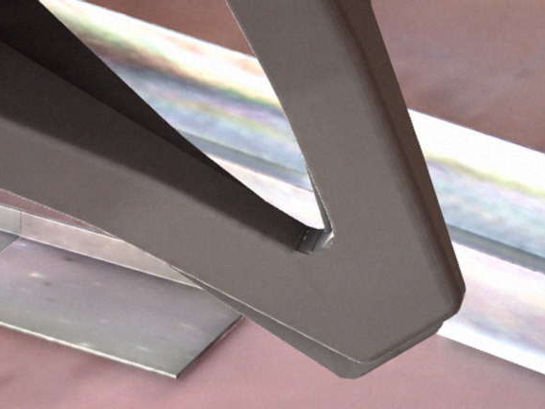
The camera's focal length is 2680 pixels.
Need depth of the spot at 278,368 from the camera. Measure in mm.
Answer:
530
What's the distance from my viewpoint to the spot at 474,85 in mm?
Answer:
648
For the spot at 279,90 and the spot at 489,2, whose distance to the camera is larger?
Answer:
spot at 489,2
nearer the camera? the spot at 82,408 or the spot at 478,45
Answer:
spot at 82,408
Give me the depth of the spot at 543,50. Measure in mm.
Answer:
666
